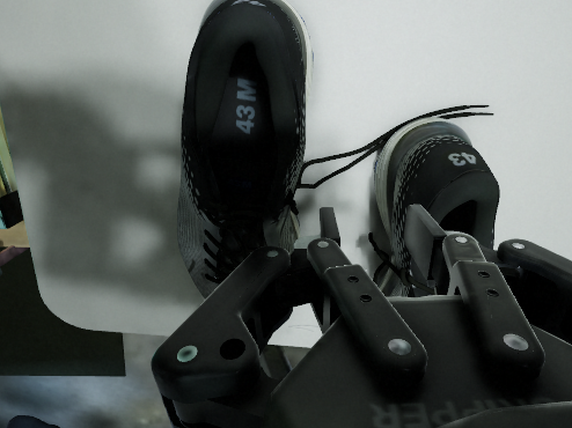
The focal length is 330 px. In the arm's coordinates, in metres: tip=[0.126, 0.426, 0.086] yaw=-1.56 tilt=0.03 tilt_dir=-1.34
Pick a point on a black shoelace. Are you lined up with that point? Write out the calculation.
Black shoelace: pixel (378, 140)
Going straight down, the gripper lands at: (335, 158)
Error right in the image: about 0.037 m
Error up in the image: about 0.016 m
Image right, in the arm's axes = (cos(yaw), sin(yaw)) = (cos(-1.56), sin(-1.56)) = (0.011, -1.000)
Image up, in the arm's axes = (-sin(yaw), cos(yaw)) = (1.000, 0.011)
Move = error right * image right + error up * image up = 0.037 * (0.011, -1.000) + 0.016 * (1.000, 0.011) = (0.016, -0.037) m
New position = tip + move = (0.126, 0.426) + (0.016, -0.037) = (0.142, 0.389) m
Length of the move = sqrt(0.016^2 + (-0.037)^2) = 0.040 m
Lined up (within 0.02 m)? 0.040 >= 0.02, so no
